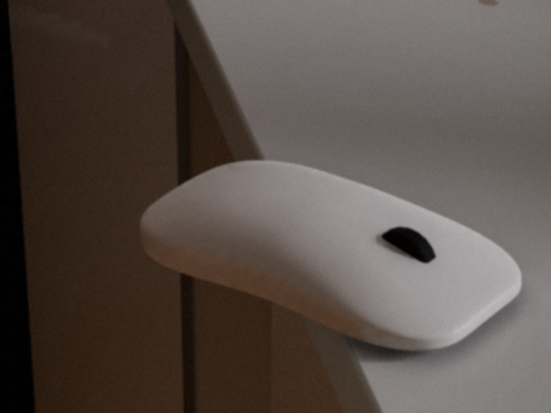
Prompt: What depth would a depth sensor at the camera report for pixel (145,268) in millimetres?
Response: ~1155 mm

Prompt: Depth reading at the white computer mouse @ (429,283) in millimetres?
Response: ~524 mm

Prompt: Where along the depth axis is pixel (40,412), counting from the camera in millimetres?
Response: ~1184 mm

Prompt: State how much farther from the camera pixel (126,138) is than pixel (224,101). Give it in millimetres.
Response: ~432 mm

